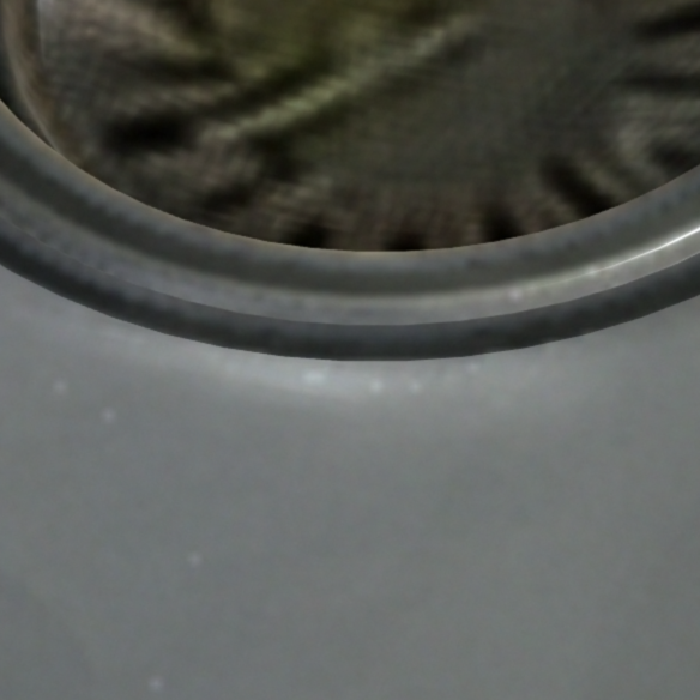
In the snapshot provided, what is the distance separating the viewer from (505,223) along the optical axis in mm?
328

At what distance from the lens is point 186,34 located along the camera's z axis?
345 millimetres

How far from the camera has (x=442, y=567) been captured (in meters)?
0.273

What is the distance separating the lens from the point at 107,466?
0.281 meters

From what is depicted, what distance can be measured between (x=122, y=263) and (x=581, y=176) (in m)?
0.055

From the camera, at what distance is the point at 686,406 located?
28.3cm

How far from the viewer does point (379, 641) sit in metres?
0.268

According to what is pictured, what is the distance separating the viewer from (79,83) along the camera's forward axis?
338 mm

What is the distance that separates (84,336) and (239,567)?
0.029 meters

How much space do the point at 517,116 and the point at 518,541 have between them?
0.075m

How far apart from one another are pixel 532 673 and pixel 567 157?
0.082 metres

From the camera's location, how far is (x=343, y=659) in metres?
0.266

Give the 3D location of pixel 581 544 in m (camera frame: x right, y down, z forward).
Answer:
(0.019, 0.016, 0.274)

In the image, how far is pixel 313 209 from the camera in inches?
13.06

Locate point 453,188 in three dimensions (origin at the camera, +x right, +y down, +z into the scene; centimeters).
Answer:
(1.0, -1.6, 33.3)

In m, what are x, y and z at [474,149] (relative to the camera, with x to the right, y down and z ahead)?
(0.012, -0.020, 0.337)

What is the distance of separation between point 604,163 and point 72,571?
0.083 meters
